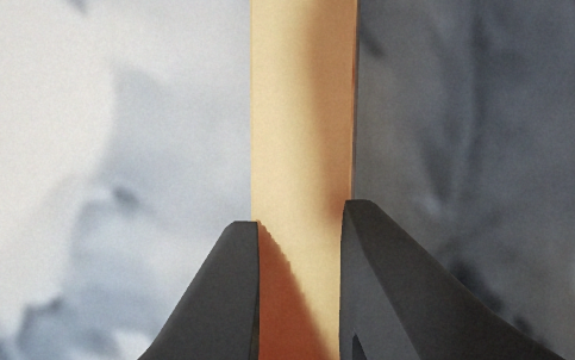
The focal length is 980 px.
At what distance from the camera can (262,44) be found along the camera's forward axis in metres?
0.103

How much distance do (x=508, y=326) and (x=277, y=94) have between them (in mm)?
43

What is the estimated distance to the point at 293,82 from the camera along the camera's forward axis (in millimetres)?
104

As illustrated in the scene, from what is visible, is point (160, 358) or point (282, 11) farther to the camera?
point (282, 11)

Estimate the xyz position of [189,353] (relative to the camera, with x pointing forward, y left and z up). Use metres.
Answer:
(0.071, 0.007, -0.013)

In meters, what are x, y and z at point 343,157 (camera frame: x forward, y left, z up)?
(0.105, -0.006, 0.002)

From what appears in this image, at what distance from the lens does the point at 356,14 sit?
103 millimetres

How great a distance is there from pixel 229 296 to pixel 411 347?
0.020 metres

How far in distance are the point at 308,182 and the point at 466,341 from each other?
4.1 cm

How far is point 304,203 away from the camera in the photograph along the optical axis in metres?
0.106

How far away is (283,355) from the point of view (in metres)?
0.109

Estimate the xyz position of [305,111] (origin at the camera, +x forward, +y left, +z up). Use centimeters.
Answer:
(10.4, -0.2, 0.7)

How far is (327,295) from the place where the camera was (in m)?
0.108

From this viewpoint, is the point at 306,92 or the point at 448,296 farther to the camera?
the point at 306,92

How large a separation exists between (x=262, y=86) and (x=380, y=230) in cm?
2.2

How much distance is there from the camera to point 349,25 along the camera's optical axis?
0.103 meters

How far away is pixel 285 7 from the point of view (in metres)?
0.102

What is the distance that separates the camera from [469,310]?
0.072 metres

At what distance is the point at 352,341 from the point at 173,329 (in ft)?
0.085

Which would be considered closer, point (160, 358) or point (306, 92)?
point (160, 358)
